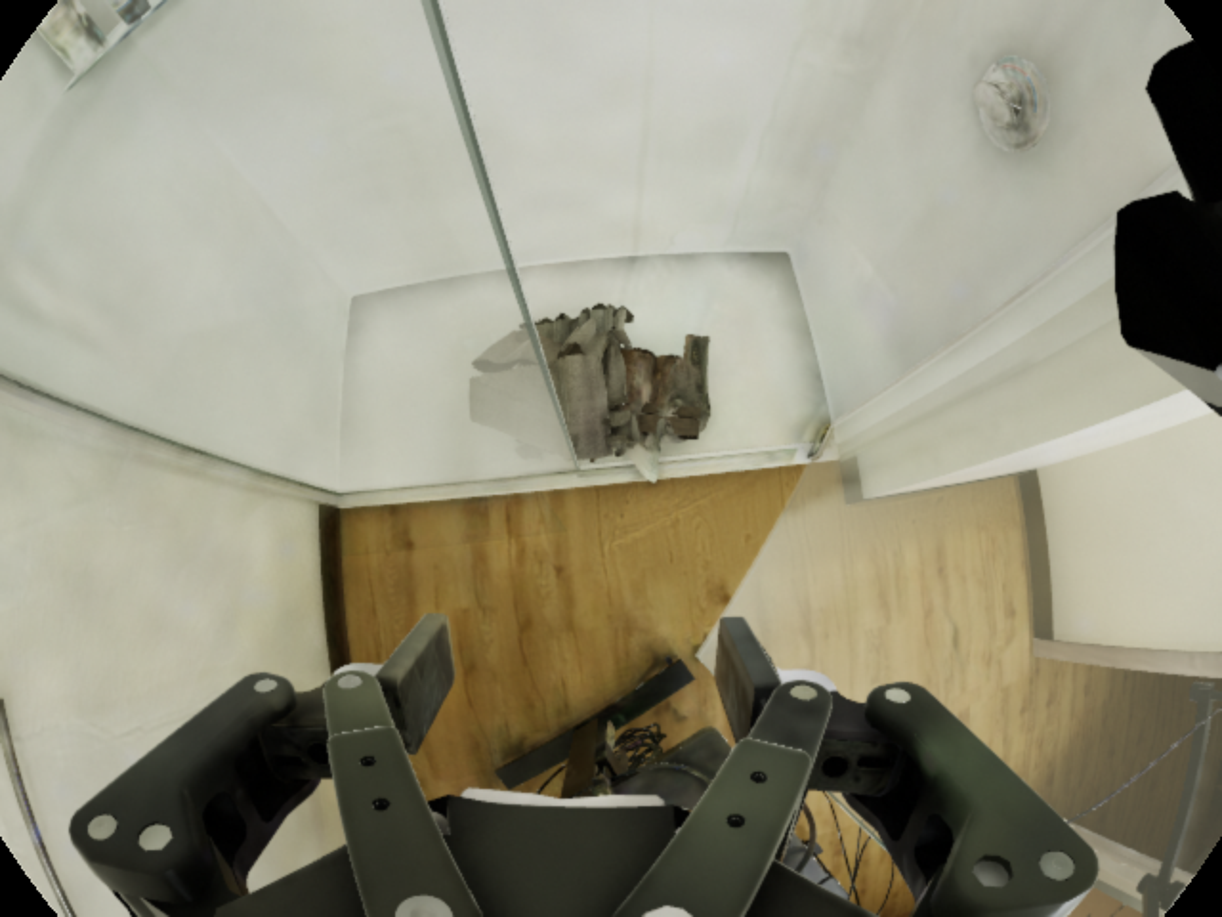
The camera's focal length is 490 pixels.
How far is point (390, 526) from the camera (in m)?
1.351
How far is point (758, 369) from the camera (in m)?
1.437
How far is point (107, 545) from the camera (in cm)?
49.7
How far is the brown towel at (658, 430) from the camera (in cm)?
135.0
